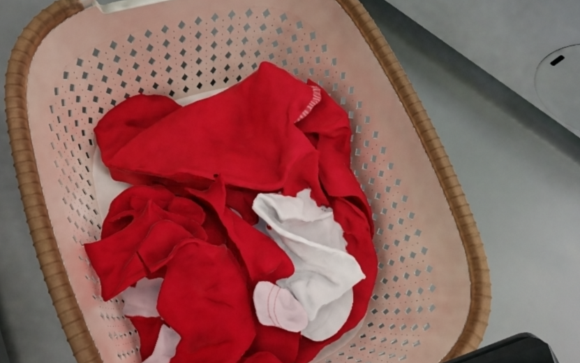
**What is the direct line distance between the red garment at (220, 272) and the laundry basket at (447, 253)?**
145 millimeters

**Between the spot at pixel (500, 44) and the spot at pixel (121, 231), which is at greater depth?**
The spot at pixel (500, 44)

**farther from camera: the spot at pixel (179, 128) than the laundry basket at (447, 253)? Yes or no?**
Yes

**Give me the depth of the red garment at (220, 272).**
336 millimeters

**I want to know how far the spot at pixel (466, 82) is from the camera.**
536 millimeters

